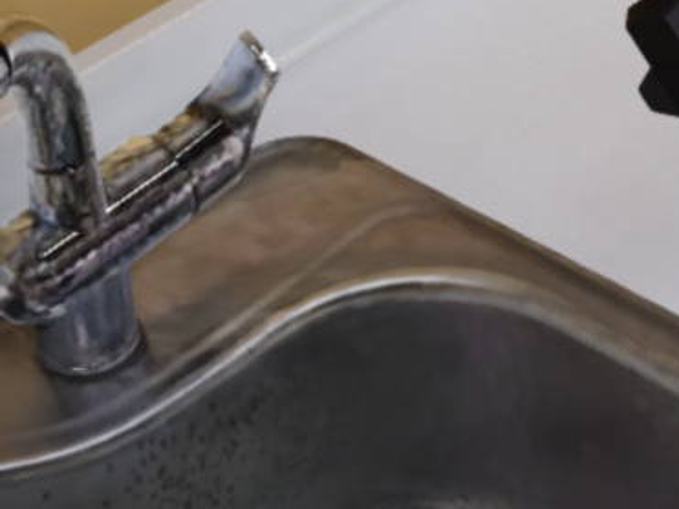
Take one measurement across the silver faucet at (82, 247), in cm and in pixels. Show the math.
Physical span ≈ 11.6 cm
Edges: (36, 354), (132, 135)
Apparent span = sqrt((132 - 36)^2 + (354 - 135)^2) = 239 px
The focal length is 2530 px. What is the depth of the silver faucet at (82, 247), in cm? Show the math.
Distance = focal length * physical span / apparent span = 2530 * 11.6 / 239 = 122.8 cm
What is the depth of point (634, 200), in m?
1.308
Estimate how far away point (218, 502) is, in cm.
126.3
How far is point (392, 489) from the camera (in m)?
1.349
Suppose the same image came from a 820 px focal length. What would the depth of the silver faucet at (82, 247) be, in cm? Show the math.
Distance = focal length * physical span / apparent span = 820 * 11.6 / 239 = 39.8 cm
